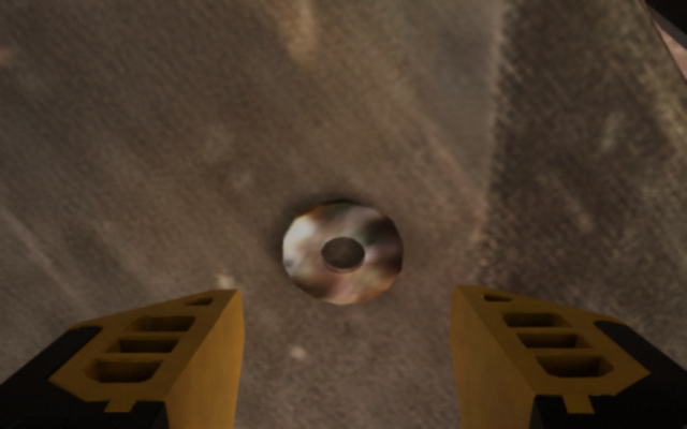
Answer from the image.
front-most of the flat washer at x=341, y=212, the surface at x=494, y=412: The surface at x=494, y=412.
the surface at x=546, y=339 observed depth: 13.6 cm.
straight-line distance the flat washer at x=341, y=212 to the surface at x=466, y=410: 5.7 cm.
